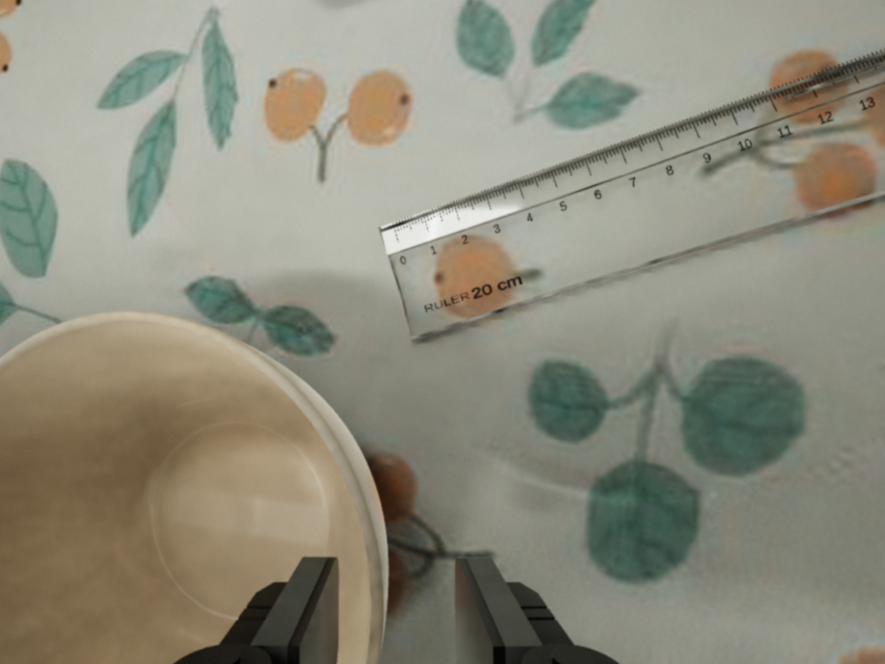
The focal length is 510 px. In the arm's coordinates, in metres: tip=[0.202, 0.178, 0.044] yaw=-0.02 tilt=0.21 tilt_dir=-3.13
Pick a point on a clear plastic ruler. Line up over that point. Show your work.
Clear plastic ruler: pixel (832, 140)
Spot straight below the gripper: (439, 528)
Offset right in the picture ≈ 0.105 m
Offset up in the picture ≈ 0.109 m
Picture right, in the arm's axes = (cos(yaw), sin(yaw)) = (cos(-0.02), sin(-0.02)) = (1.000, -0.020)
Picture up, in the arm's axes = (-sin(yaw), cos(yaw)) = (0.020, 1.000)
Move = offset right × picture right + offset up × picture up = 0.105 × (1.000, -0.020) + 0.109 × (0.020, 1.000) = (0.107, 0.107) m
New position = tip + move = (0.202, 0.178) + (0.107, 0.107) = (0.309, 0.285) m
Distance to move = √(0.107² + 0.107²) = 0.151 m
Lined up already (within 0.02 m)? 0.151 ≥ 0.02, so no
